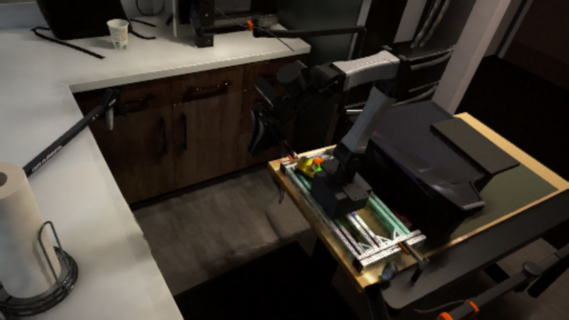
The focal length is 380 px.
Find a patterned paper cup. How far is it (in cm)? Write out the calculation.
Pixel: (119, 33)
Opposite edges: (117, 19), (117, 50)
Span in pixels = 50 - 19 = 31 px
True span ≈ 13.8 cm
Distance = focal length * true span / span in pixels = 380 * 13.8 / 31 = 169.2 cm
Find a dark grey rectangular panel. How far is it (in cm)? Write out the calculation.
Pixel: (489, 163)
Opposite edges: (441, 121), (506, 171)
Span in pixels = sqrt((506 - 441)^2 + (171 - 121)^2) = 82 px
True span ≈ 29.8 cm
Distance = focal length * true span / span in pixels = 380 * 29.8 / 82 = 138.1 cm
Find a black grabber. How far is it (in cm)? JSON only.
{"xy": [113, 101], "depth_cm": 141.8}
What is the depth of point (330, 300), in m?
1.886
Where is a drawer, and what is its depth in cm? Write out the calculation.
Pixel: (233, 79)
Opposite edges: (171, 90), (243, 77)
Span in pixels = sqrt((243 - 171)^2 + (90 - 77)^2) = 73 px
True span ≈ 37.5 cm
Distance = focal length * true span / span in pixels = 380 * 37.5 / 73 = 195.2 cm
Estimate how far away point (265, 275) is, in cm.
193.3
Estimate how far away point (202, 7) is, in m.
1.755
